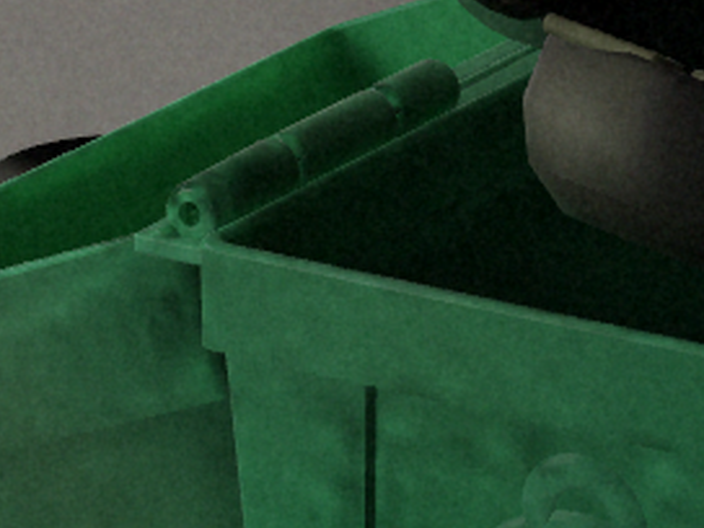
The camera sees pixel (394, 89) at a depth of 516 mm.
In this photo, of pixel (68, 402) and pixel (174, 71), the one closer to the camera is pixel (68, 402).
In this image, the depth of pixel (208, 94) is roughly 624 mm.
